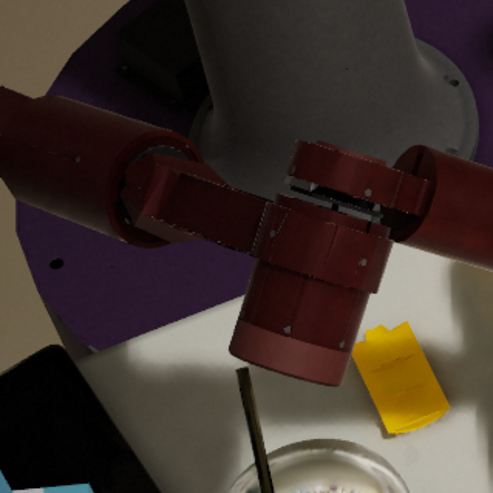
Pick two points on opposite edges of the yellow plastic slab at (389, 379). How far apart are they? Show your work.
Actual size ≈ 3.6 cm
Opposite edges: (369, 390), (427, 361)
Apparent size = √((427 − 369)² + (390 − 361)²) = 65 px
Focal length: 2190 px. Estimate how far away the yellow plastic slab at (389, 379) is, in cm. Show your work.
Depth = focal length × actual size / apparent size = 2190 × 3.6 / 65 = 121.3 cm
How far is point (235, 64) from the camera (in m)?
1.701
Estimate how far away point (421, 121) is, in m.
1.814
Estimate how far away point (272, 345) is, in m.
0.959
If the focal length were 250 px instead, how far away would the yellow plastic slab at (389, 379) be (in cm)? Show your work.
Depth = focal length × actual size / apparent size = 250 × 3.6 / 65 = 13.8 cm
